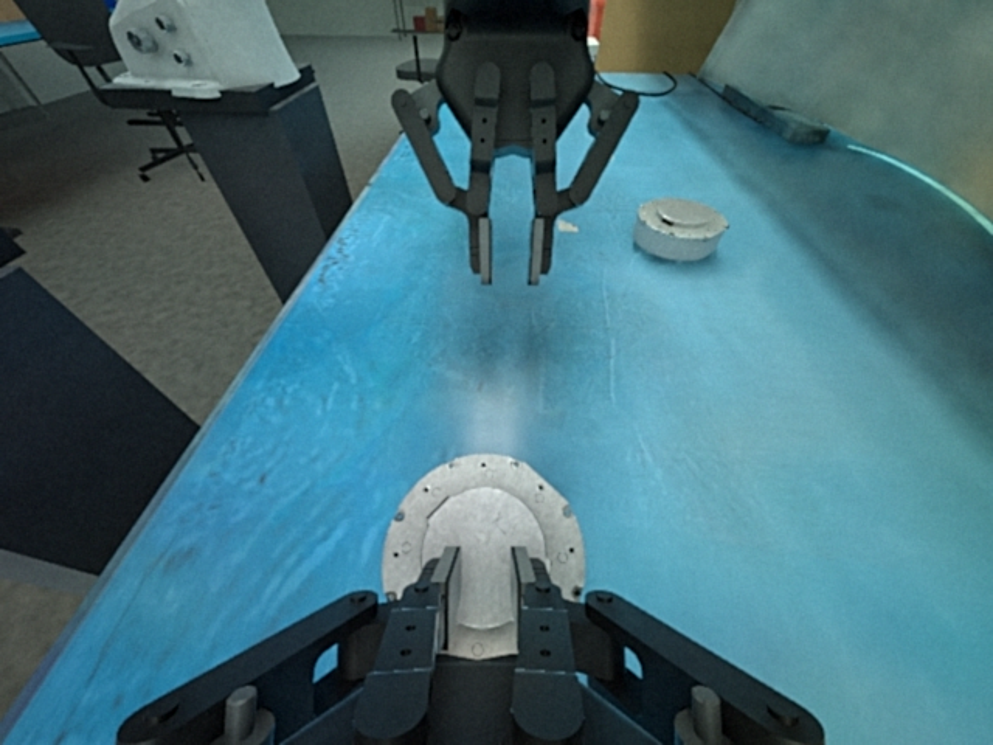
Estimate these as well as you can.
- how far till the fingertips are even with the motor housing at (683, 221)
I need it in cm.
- about 21.6 centimeters
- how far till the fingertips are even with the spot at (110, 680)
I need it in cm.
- about 3.3 centimeters
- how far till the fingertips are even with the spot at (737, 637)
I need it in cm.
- about 4.3 centimeters
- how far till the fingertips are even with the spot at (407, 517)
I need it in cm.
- about 2.7 centimeters
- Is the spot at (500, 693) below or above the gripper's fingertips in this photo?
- below
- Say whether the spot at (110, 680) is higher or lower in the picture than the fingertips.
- lower
